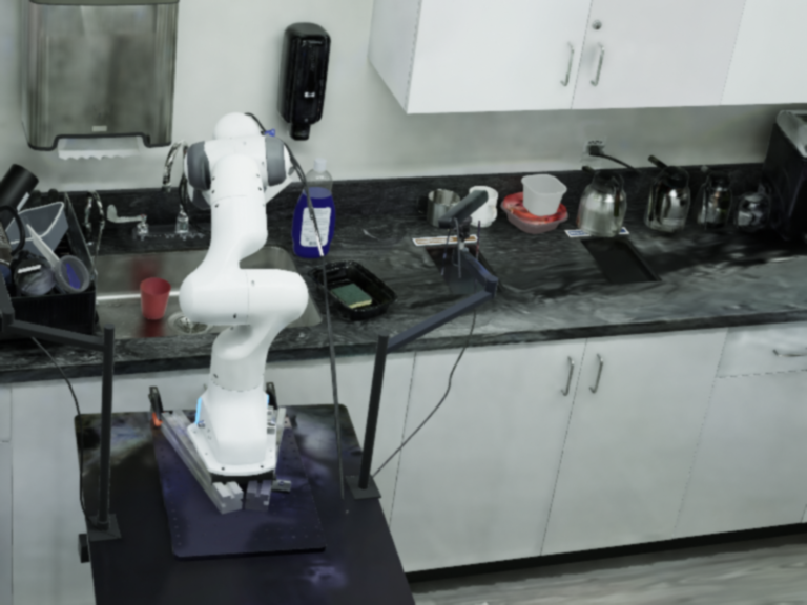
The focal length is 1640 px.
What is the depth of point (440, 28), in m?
3.815
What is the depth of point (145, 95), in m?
3.812
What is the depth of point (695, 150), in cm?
466.3
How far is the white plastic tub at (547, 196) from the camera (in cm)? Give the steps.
Physical size ≈ 11.5 cm
Edges: (523, 196), (565, 193)
Size in pixels = √((565 - 523)² + (196 - 193)²) = 42 px
Distance from the camera = focal length · physical size / size in pixels = 1640 · 11.5 / 42 = 449.0 cm
